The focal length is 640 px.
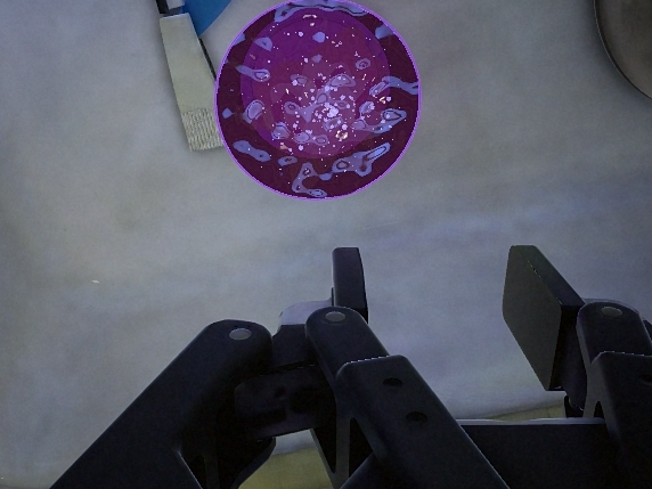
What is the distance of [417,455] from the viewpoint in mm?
82

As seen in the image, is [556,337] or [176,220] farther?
[176,220]

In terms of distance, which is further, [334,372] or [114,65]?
[114,65]

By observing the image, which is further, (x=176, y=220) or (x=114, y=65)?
(x=176, y=220)

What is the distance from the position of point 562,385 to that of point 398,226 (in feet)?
1.09

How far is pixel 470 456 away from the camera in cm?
8.2

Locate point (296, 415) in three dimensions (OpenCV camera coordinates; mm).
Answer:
(-6, 33, 124)

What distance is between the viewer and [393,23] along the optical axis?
1.324 ft

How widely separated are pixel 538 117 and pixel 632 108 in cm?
6.3

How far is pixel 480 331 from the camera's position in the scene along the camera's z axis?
0.39 metres

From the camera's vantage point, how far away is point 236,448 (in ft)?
0.40

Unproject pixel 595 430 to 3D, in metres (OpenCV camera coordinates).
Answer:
(0.041, 0.029, 0.098)

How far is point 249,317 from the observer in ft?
1.44

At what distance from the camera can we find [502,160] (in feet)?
1.48

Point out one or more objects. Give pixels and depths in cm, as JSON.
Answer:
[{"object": "white-handled utensil", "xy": [190, 82], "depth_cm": 40.1}, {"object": "purple bowl", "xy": [308, 100], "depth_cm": 37.6}]

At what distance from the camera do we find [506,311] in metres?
0.17

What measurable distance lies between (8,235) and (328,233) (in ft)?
0.74

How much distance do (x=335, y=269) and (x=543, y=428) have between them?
6.7 cm
